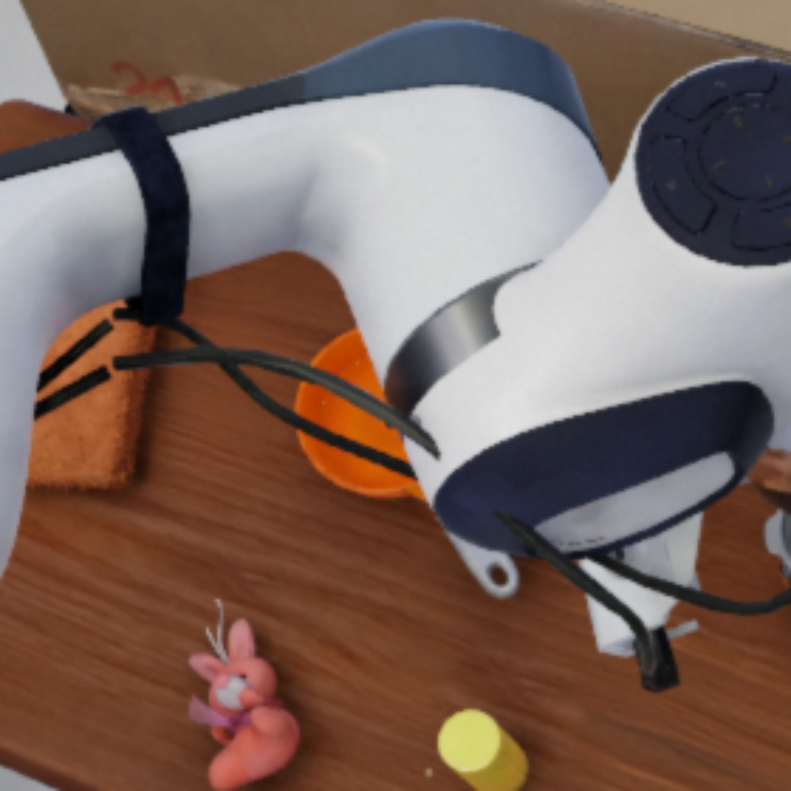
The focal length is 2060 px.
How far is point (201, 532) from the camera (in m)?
1.08
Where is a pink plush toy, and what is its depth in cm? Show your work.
Pixel: (255, 738)
Opposite edges: (192, 720), (276, 689)
Apparent size = sqrt((276 - 192)^2 + (720 - 689)^2) = 90 px
Physical size ≈ 4.4 cm
Depth = focal length * physical size / apparent size = 2060 * 4.4 / 90 = 100.7 cm
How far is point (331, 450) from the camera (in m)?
1.06
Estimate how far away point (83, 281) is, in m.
0.63
